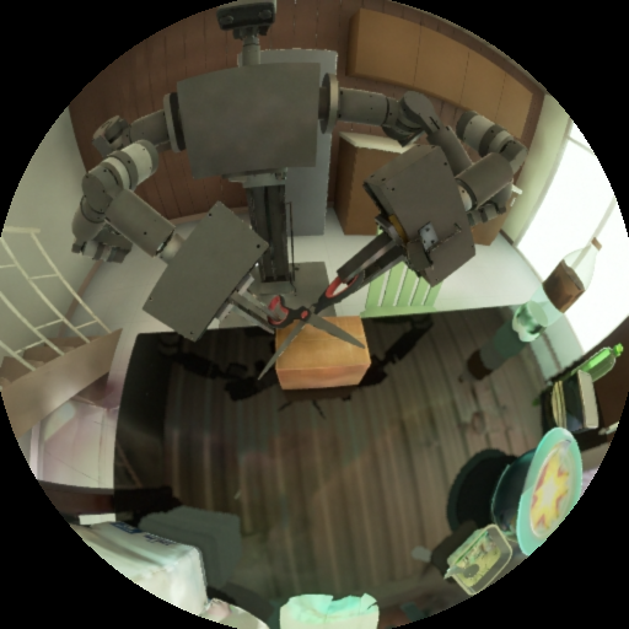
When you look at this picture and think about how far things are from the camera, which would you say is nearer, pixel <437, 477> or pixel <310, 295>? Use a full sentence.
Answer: Looking at pixel <437, 477> and pixel <310, 295>, the camera sits closer to pixel <437, 477>.
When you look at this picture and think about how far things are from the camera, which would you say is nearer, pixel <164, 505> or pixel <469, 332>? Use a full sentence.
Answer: Looking at pixel <164, 505> and pixel <469, 332>, the camera sits closer to pixel <164, 505>.
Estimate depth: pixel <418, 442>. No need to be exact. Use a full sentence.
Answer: From the lens, pixel <418, 442> is about 12 inches away.
